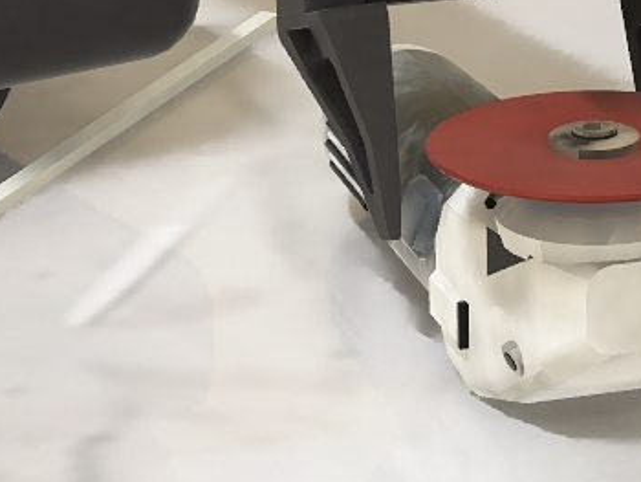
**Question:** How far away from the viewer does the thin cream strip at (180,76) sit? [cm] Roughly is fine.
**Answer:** 148

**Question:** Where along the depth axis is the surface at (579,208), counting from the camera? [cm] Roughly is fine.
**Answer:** 113

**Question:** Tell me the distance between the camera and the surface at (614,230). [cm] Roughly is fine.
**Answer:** 112

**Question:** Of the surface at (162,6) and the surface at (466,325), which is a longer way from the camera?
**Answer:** surface at (162,6)

